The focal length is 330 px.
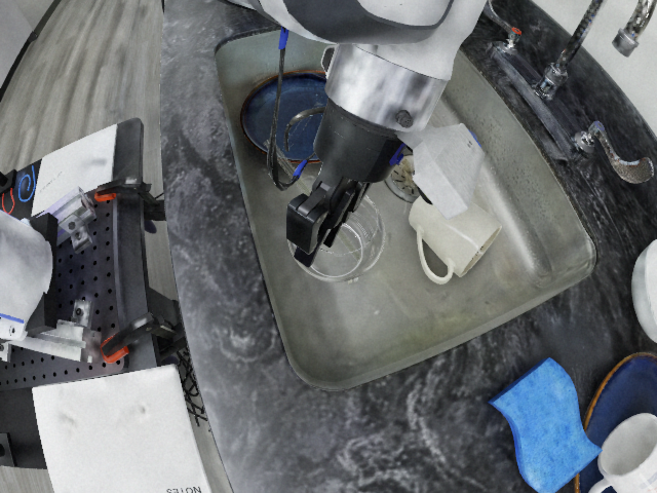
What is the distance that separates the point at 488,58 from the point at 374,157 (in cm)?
38.7

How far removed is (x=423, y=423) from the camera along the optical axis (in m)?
0.254

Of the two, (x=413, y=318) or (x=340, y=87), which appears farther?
(x=413, y=318)

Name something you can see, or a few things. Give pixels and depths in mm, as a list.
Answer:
- cream mug [475,231]: 384 mm
- faucet handle [622,167]: 289 mm
- blue sponge [545,404]: 227 mm

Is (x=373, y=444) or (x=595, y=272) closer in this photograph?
(x=373, y=444)

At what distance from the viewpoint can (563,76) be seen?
13.41 inches

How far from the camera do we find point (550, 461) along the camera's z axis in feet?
0.662

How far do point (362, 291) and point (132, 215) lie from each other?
0.370m

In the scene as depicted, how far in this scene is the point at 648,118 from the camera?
280 millimetres

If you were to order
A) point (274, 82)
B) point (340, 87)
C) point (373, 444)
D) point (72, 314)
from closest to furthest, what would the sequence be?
1. point (340, 87)
2. point (373, 444)
3. point (72, 314)
4. point (274, 82)

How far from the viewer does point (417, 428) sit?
0.828 feet

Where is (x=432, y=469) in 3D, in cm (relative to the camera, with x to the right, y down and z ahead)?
(9.2, 19.7, 23.8)

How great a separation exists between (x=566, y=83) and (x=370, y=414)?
548 mm

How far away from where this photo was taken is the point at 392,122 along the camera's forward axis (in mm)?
219

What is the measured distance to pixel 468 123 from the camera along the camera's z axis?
52.3 cm

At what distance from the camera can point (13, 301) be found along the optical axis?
11.02 inches

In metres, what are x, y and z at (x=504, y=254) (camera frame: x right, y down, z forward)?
(0.275, 0.012, 0.470)

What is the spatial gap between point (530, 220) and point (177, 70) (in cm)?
58.2
